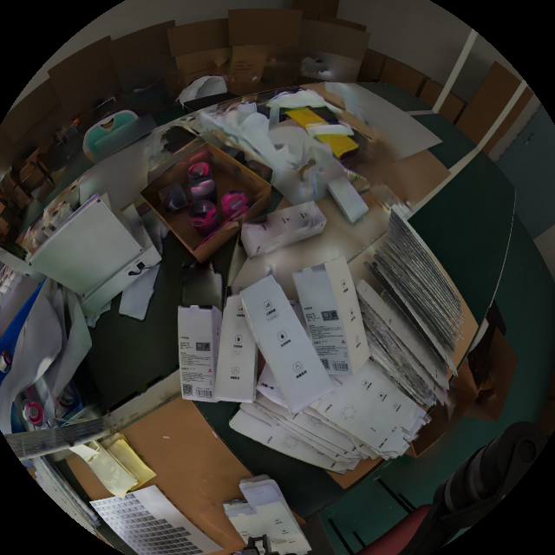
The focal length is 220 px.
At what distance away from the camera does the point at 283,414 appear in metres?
0.340

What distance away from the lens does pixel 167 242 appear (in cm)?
47.8

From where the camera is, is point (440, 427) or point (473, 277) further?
point (440, 427)

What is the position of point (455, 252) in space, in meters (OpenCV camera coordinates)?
(0.561, -0.078, 0.523)

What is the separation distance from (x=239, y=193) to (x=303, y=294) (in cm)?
28.3

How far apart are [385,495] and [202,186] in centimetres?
182.0

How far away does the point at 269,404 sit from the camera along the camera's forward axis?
1.135 ft

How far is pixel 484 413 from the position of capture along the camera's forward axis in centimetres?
59.7

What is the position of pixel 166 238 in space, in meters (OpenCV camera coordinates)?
(-0.274, -0.097, 0.482)

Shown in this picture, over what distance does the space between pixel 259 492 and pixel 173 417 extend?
0.226 m

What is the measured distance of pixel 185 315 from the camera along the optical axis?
36.4 centimetres

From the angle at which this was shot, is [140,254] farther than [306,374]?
Yes

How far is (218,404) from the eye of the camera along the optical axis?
0.358m

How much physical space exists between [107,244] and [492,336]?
5.117 feet

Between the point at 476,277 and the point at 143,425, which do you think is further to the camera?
the point at 476,277

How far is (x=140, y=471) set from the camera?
268 millimetres

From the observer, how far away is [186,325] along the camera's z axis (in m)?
0.358
